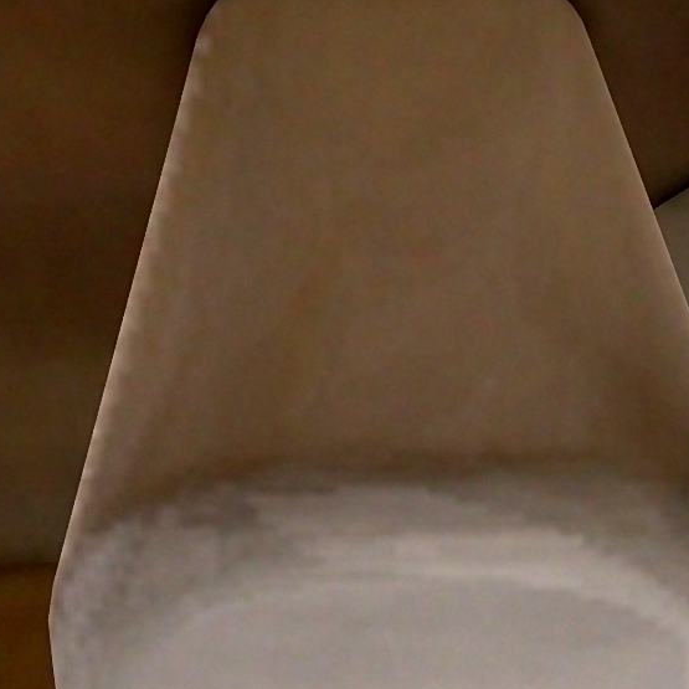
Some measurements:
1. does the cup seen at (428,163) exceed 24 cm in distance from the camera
no
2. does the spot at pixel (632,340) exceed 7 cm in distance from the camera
yes
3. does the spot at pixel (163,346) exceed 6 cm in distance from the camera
yes
